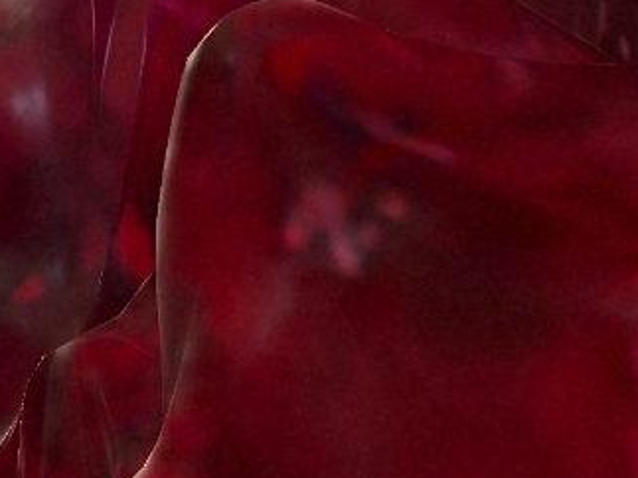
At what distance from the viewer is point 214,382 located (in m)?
0.24

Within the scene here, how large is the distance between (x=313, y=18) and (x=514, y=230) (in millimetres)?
41

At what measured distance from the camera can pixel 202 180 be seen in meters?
0.25

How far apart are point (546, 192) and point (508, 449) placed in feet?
0.12

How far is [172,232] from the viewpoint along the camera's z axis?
0.832 feet

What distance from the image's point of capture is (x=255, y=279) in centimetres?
24.2

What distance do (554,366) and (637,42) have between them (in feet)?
0.18

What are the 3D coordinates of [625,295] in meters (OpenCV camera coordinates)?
(0.039, 0.007, 0.229)

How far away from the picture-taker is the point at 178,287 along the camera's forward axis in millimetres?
256

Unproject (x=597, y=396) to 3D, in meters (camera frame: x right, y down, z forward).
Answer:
(0.035, 0.020, 0.229)

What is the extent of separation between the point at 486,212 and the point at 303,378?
0.107 ft

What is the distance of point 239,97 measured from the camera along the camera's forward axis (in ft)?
0.78

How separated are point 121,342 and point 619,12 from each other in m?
0.13

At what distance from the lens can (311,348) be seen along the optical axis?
236 mm

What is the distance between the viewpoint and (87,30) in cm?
38.2

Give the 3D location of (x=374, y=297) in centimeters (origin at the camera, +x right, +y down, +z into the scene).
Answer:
(0.7, 0.8, 23.4)

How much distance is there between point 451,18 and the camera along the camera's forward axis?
12.44 inches
